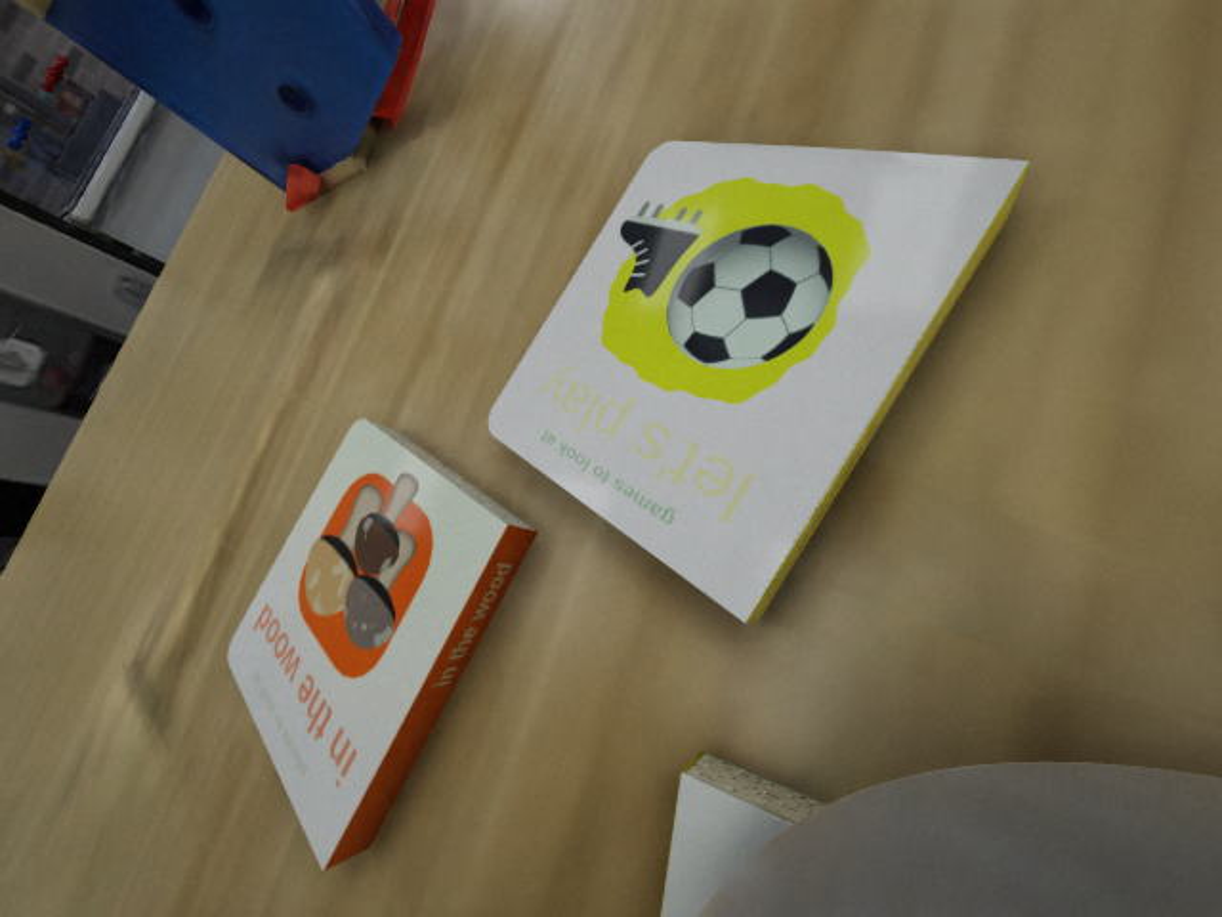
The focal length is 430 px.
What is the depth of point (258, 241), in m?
0.310
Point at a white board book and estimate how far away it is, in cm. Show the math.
Pixel: (335, 698)
Endpoints: (281, 780), (448, 466)
Size in pixels = √((448 − 281)² + (780 − 466)²) = 356 px
Actual size ≈ 10.3 cm
Distance from the camera = focal length × actual size / size in pixels = 430 × 10.3 / 356 = 12.4 cm
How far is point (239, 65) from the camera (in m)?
0.206
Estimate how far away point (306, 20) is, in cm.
18.5
